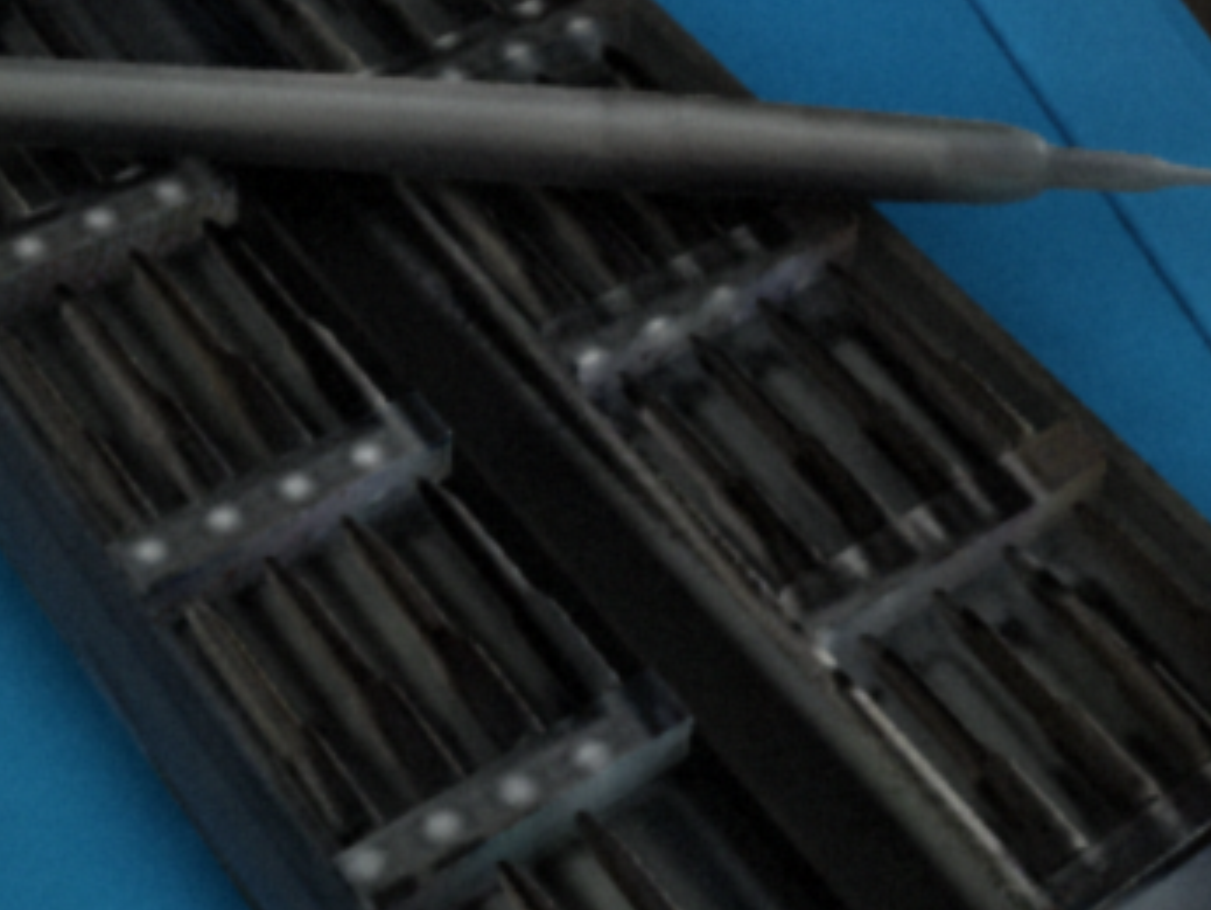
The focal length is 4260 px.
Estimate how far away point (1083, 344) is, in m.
0.394
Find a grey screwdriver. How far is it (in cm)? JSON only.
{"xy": [344, 127], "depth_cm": 37.7}
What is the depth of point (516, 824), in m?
0.334
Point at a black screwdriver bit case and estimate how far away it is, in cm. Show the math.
Location: (708, 712)
Opposite edges: (147, 761), (903, 234)
Apparent size = √((903 − 147)² + (761 − 234)²) = 922 px
Real size ≈ 8.3 cm
Distance from the camera = focal length × real size ÷ apparent size = 4260 × 8.3 ÷ 922 = 38.3 cm
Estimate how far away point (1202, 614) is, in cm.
35.3
